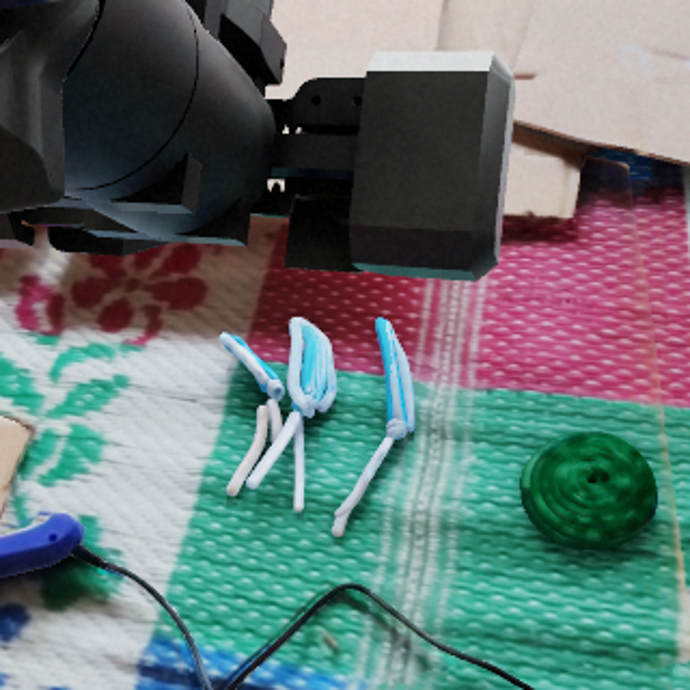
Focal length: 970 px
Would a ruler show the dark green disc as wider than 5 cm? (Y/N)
Y.
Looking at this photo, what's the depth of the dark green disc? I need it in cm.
49.3 cm.
